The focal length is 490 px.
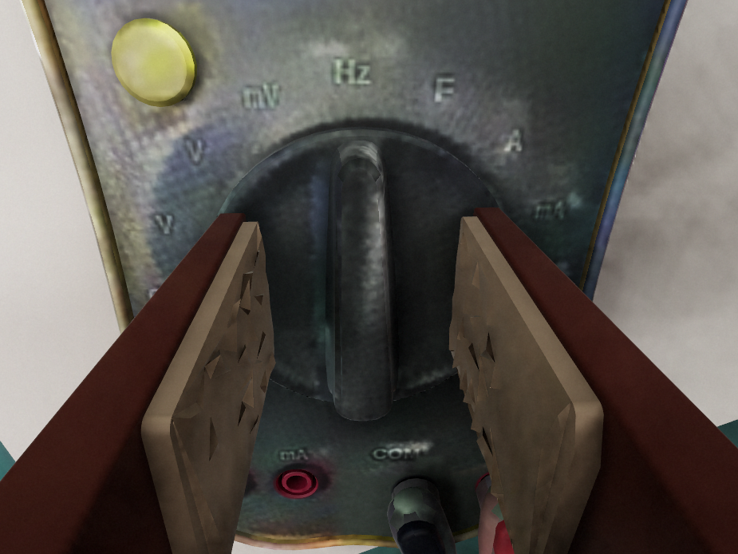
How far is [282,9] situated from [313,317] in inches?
1.76

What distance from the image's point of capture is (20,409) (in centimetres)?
13.6

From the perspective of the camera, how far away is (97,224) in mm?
73

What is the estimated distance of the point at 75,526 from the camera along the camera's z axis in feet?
0.082

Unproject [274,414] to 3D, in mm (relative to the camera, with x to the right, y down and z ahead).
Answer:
(-18, 26, 92)

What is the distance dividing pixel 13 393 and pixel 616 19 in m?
0.163

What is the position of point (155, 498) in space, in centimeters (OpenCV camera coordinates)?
(-1.5, 1.6, 3.5)

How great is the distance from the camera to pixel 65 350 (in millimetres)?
132

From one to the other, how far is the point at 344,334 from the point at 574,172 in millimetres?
42

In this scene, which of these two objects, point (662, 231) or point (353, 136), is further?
point (662, 231)

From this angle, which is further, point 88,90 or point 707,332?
point 707,332

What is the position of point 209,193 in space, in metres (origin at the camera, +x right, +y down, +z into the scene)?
(-0.024, -0.012, 0.072)

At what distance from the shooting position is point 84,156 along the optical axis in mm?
68

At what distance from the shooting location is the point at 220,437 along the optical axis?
0.137 ft

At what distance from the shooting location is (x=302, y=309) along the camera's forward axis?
0.081 m

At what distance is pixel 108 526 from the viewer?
28 mm

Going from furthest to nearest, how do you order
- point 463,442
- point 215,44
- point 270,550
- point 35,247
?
point 270,550
point 35,247
point 463,442
point 215,44

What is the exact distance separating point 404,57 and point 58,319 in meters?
0.117

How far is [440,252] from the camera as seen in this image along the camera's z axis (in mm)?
77

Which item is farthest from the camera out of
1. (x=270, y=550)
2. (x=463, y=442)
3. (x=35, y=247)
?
(x=270, y=550)

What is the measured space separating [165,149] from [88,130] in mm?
10

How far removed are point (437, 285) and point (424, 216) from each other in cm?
1.2

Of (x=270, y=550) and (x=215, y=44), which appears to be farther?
(x=270, y=550)
